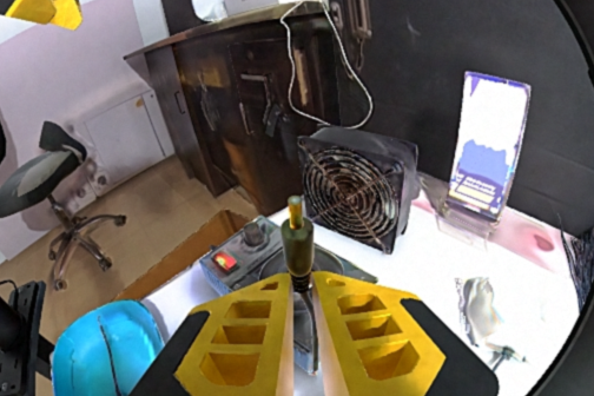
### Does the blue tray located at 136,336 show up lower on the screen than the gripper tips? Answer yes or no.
Yes

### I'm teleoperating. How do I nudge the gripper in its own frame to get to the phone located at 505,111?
8.6 inches to the right, 1.7 inches up, 6.1 inches forward

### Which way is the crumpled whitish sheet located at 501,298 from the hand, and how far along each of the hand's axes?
7.0 inches to the right, 3.6 inches down, 1.7 inches forward

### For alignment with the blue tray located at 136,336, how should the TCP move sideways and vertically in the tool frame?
6.5 inches to the left, 6.9 inches down

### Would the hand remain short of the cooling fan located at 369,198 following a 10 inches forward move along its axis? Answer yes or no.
No

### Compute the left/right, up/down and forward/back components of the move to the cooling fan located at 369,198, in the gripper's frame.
3.1 inches to the right, 2.2 inches down, 6.4 inches forward

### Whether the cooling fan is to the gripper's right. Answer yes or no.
Yes

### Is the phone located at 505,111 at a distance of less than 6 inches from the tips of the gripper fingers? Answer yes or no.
No

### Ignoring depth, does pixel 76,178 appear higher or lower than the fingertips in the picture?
Higher

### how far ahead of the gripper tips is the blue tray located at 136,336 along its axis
3.0 inches

